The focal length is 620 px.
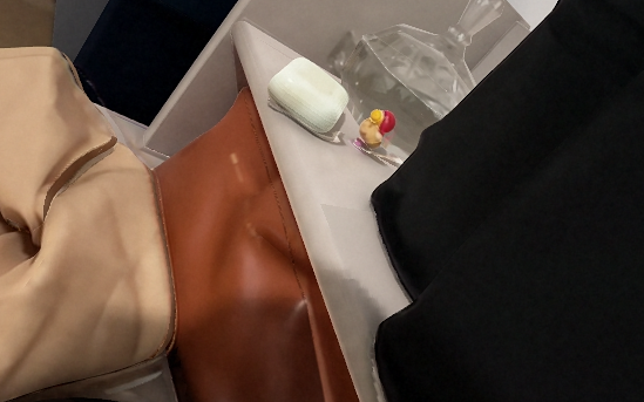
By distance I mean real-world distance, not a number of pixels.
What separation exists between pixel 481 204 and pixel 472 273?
0.074m

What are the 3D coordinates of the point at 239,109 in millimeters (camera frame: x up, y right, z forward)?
(59, -53, 406)

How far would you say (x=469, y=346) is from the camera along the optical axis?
0.193 metres

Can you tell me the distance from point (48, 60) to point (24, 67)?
15 mm

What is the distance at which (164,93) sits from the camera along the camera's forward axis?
0.478 meters

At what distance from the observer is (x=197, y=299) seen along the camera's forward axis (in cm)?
32.7

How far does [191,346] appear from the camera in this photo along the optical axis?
0.322 m

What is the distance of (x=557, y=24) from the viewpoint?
0.266 metres

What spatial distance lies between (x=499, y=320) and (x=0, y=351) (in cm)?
18.6

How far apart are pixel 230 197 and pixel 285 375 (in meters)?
0.108

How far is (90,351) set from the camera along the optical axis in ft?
0.887

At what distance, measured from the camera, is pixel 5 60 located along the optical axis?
0.372m

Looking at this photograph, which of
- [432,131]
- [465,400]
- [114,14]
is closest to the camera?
[465,400]

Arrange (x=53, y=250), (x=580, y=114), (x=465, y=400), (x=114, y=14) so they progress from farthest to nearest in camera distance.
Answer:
(x=114, y=14) → (x=53, y=250) → (x=580, y=114) → (x=465, y=400)

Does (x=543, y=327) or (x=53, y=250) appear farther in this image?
(x=53, y=250)

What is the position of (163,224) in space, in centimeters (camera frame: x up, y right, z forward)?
(-1.4, -9.7, 38.2)

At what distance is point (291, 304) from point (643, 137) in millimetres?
183

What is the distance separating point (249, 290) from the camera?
31.0 centimetres

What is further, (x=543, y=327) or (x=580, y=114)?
(x=580, y=114)

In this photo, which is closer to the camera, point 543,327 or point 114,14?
point 543,327

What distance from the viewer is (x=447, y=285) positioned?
208mm

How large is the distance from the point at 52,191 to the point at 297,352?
15.1 centimetres

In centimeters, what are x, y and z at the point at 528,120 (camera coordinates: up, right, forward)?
(3.4, 8.6, 25.7)
